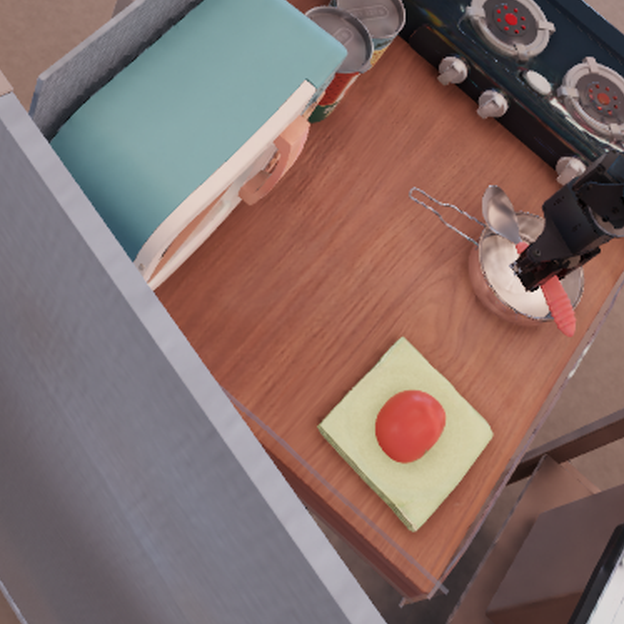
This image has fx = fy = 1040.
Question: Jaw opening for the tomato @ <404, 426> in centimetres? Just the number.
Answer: 5.5

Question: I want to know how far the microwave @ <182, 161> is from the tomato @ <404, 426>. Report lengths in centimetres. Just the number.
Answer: 26.7

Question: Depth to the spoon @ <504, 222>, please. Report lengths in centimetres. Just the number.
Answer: 85.8

